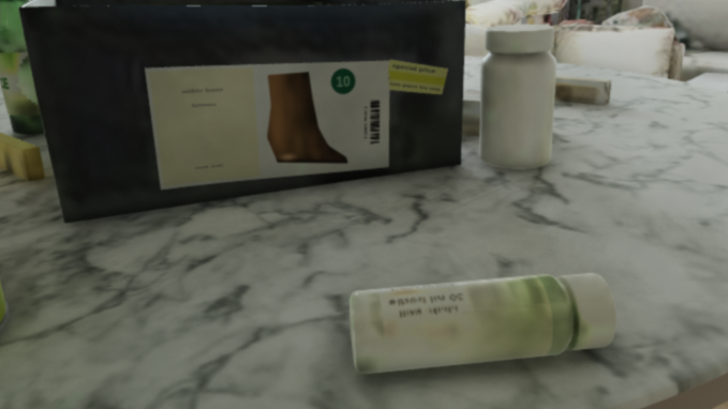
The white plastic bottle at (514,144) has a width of 5 centimetres.
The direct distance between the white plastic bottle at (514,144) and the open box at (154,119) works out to 24 centimetres.
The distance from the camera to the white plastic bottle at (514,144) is 44 centimetres.
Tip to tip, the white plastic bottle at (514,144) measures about 8 centimetres.
